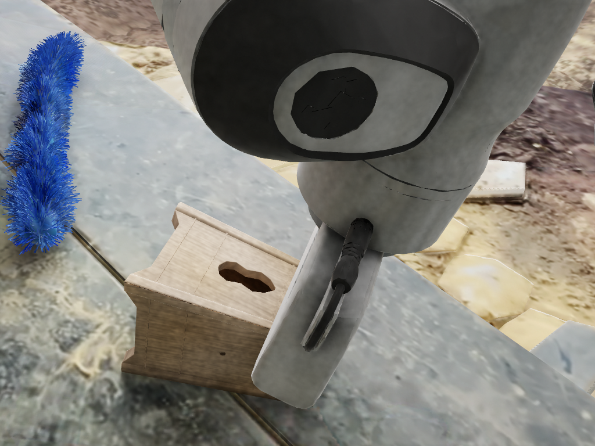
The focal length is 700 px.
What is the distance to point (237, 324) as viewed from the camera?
428mm

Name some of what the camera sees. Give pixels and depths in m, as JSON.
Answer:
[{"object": "blue bristle brush", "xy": [42, 117], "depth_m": 0.645}]

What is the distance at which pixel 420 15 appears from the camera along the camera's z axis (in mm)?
250

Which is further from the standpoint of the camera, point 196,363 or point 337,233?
point 196,363

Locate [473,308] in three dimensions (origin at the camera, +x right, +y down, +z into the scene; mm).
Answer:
(182, 88, 726)

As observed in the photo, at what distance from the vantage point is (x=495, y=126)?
314 mm

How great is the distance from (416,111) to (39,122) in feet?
1.474

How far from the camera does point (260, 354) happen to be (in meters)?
0.365

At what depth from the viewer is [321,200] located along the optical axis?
356 mm

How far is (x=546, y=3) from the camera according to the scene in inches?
10.67

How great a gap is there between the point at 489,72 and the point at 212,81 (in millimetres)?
116

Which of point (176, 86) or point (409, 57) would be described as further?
point (176, 86)

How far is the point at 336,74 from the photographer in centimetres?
24.5

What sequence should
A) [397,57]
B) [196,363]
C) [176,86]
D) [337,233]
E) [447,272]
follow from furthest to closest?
[176,86], [447,272], [196,363], [337,233], [397,57]

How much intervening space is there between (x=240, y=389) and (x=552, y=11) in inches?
12.01

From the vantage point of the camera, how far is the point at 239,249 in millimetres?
471

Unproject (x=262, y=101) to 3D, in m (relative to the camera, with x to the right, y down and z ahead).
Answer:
(-0.012, -0.043, 0.247)
